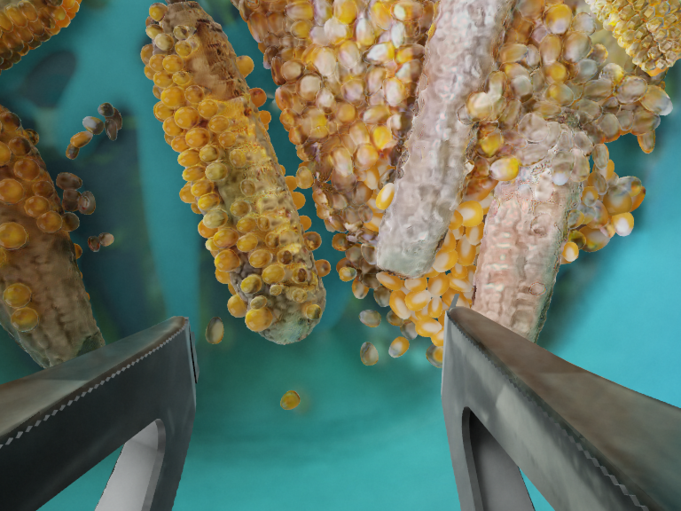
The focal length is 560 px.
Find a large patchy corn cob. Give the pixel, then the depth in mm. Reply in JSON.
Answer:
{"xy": [237, 151], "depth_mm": 202}

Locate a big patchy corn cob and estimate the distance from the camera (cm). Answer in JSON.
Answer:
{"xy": [11, 227], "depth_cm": 20.4}

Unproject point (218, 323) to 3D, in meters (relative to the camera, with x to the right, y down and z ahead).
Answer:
(-0.054, 0.030, 0.247)

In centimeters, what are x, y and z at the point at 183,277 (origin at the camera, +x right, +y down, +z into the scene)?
(-6.9, 1.0, 24.8)

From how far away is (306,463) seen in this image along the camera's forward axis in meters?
0.24

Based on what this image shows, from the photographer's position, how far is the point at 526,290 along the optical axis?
8.45 inches

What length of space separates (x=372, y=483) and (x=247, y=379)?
0.233 feet

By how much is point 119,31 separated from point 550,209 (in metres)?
0.19

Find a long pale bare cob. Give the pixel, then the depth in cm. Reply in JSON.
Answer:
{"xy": [453, 63], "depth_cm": 20.2}

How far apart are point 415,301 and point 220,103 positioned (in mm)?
111

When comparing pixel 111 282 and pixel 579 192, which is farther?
pixel 111 282

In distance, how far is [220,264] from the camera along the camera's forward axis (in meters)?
0.21

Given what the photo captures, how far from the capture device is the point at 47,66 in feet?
0.79

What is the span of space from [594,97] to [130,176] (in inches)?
7.62

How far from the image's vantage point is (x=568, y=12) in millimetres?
202

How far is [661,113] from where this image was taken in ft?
0.70

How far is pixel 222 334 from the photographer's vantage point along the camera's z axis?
24.7 cm

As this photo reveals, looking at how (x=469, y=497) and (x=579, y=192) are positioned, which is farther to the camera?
(x=579, y=192)

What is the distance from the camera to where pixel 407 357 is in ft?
0.82

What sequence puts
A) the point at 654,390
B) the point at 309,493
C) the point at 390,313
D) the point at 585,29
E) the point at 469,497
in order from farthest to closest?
the point at 390,313 > the point at 309,493 > the point at 585,29 > the point at 654,390 > the point at 469,497
